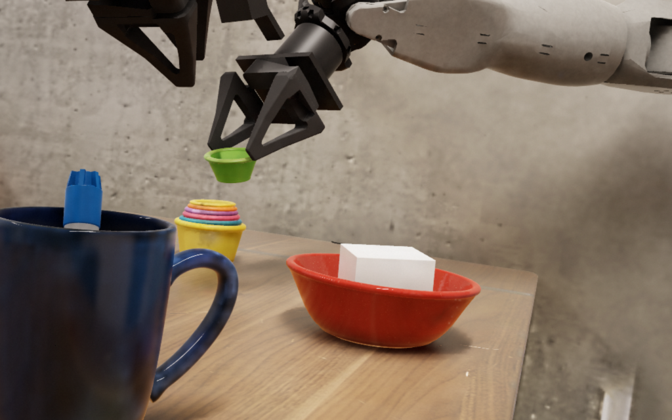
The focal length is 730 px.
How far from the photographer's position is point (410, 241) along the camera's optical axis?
1185 millimetres

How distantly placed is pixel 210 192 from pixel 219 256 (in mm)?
924

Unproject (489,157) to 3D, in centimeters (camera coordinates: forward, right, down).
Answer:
(114.3, 23.9, -8.1)

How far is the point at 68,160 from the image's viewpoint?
1367mm

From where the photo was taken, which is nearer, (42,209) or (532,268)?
(42,209)

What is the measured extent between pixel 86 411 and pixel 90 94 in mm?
1123

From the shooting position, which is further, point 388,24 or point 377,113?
point 377,113

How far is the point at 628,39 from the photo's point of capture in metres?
0.840

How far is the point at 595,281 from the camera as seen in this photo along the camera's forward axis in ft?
3.626

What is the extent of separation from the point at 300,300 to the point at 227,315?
34.9 cm

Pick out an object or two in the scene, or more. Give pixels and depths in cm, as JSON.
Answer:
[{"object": "red bowl", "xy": [360, 306], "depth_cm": 55.1}, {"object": "small yellow stacking cup", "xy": [231, 205], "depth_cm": 88.8}, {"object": "green stacking cup", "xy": [239, 160], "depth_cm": 65.1}]

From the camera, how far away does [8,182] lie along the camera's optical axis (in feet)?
4.621

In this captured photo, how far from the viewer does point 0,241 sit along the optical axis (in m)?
0.314

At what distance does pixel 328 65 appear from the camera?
0.715m

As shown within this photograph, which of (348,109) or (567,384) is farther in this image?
(348,109)

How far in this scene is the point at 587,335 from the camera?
111.2 cm

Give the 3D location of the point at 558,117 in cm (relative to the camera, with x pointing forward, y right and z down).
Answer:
(111.1, 33.6, -13.9)

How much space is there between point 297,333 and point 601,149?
68.3 cm
